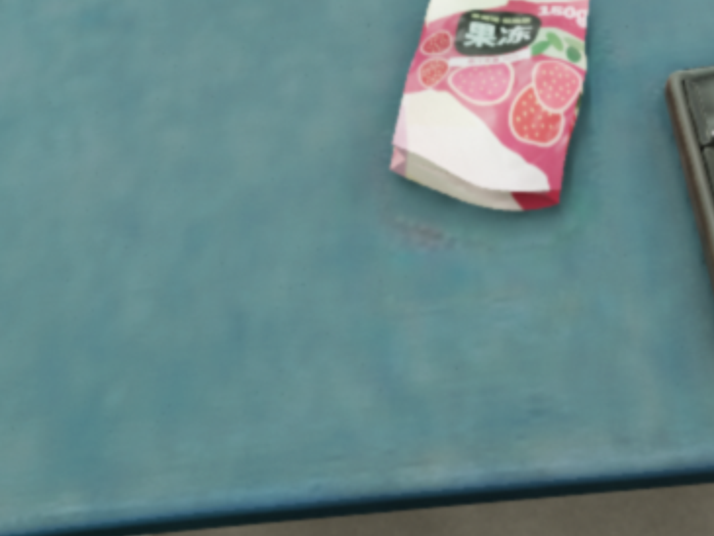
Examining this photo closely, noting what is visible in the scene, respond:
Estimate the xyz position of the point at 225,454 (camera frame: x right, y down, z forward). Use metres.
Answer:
(-0.057, 0.081, 0.450)

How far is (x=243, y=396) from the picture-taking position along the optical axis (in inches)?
18.14

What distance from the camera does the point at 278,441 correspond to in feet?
1.478

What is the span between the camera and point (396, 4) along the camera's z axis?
0.544m

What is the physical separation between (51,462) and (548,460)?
8.53 inches

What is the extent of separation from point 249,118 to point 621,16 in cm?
19.6

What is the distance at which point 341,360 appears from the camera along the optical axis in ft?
1.519

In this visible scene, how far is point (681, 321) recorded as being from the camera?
45.4cm

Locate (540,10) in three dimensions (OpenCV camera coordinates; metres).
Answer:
(0.091, -0.127, 0.512)

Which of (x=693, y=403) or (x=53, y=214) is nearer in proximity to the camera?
(x=693, y=403)

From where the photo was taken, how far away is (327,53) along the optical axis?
0.535 m

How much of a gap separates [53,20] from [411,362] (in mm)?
281

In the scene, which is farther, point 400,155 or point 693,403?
point 400,155

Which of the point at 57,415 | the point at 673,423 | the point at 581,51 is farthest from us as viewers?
the point at 581,51

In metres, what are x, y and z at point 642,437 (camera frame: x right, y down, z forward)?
(0.119, 0.071, 0.435)

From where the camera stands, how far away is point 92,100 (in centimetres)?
53.8

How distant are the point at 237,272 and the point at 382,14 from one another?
162 mm

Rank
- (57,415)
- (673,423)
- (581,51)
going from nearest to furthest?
(673,423) → (57,415) → (581,51)

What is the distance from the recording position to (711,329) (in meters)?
0.452

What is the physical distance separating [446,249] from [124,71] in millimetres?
201

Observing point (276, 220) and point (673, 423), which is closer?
point (673, 423)

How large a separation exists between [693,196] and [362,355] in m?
0.163

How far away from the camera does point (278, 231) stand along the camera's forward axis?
49.4 cm
